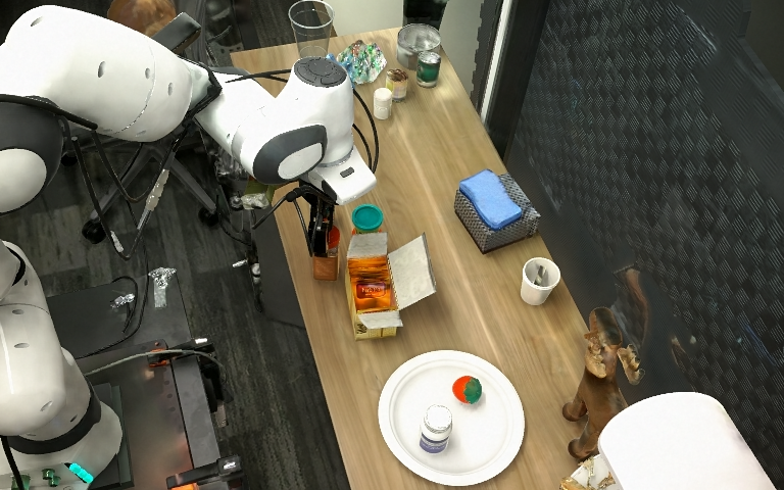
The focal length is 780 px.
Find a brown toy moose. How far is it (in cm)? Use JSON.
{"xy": [606, 395], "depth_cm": 110.1}
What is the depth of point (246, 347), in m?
2.438
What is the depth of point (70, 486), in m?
1.148
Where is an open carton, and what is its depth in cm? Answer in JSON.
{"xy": [408, 284], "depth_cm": 122.1}
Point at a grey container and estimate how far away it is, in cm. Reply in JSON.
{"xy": [405, 54], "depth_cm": 165.1}
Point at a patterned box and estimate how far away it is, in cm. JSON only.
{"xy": [522, 200], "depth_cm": 138.5}
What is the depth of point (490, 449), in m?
1.163
